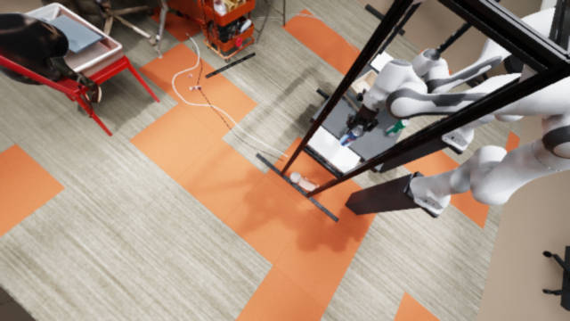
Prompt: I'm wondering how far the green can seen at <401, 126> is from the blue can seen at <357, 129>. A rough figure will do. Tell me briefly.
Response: approx 0.4 metres

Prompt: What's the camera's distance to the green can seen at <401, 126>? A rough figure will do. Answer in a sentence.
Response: It's roughly 1.1 metres from the lens.

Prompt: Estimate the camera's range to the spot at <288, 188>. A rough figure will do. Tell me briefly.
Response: Maybe 1.7 metres.

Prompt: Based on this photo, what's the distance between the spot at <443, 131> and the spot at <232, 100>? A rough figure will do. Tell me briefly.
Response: Just about 1.7 metres.

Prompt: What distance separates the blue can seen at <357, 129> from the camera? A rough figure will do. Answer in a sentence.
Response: Its depth is about 0.9 metres.

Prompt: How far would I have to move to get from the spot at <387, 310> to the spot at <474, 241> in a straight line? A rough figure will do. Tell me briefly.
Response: roughly 1.1 metres

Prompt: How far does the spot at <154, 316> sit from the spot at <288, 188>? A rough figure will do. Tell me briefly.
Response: roughly 1.2 metres

